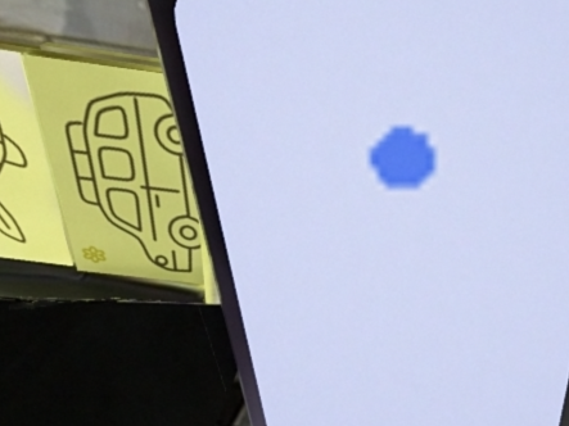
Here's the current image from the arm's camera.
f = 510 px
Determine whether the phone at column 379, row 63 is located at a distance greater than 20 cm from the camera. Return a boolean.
false
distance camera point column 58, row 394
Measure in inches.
2.6 in
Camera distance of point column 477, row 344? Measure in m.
0.095 m
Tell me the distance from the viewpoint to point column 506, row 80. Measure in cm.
7.1 cm
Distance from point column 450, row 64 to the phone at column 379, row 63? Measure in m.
0.011 m
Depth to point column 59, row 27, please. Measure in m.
0.274 m
